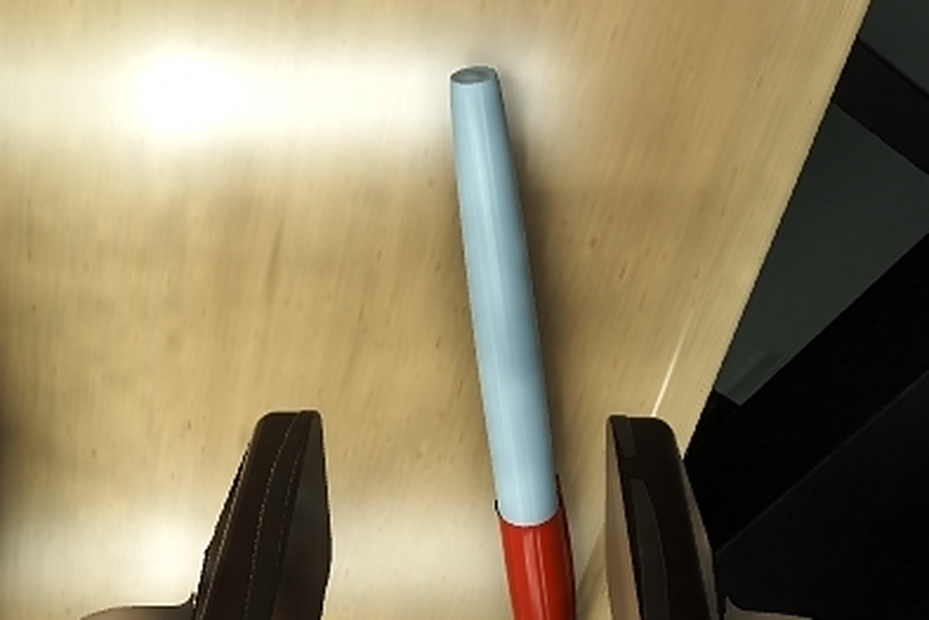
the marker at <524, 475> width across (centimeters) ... 1.0
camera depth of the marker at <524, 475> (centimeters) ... 19.6
